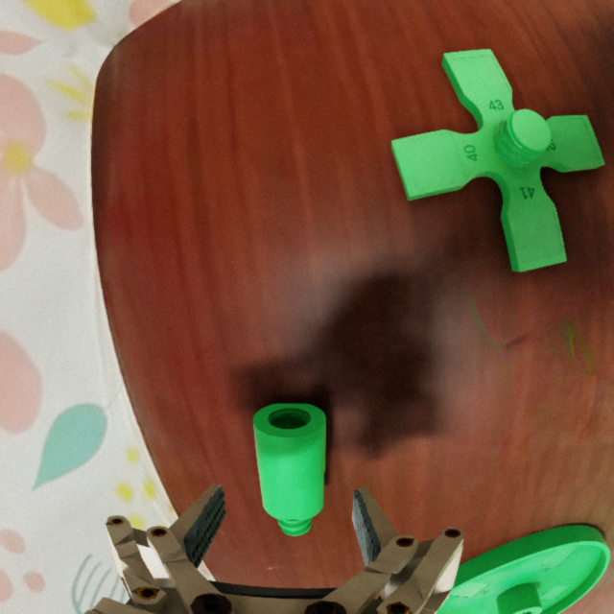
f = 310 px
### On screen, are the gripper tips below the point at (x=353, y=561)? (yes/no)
No.

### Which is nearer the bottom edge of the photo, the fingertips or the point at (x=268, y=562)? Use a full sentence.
The point at (x=268, y=562) is nearer the bottom of the photo than the fingertips.

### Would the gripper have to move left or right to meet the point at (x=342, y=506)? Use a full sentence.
With respect to the fingers, the point at (x=342, y=506) is located on the right.

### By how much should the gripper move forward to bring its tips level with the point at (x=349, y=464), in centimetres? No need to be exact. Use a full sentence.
To be level with the point at (x=349, y=464), the gripper must still advance 4 centimetres.

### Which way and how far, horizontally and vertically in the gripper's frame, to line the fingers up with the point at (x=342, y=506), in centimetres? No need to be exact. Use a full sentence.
It's 4 centimetres to the right and 3 centimetres down in the gripper's frame.

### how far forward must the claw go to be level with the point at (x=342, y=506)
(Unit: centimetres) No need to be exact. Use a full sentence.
Ignoring sideways offset, the point at (x=342, y=506) is ahead of the fingertips along the tool axis by 5 centimetres.

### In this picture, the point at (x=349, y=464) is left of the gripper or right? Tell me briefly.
The point at (x=349, y=464) is positioned to the gripper's right.

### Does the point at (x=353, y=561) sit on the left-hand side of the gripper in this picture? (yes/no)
no

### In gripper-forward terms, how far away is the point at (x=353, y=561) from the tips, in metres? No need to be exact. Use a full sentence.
Looking down the gripper's axis, the fingertips are behind the point at (x=353, y=561) by 0.07 metres.

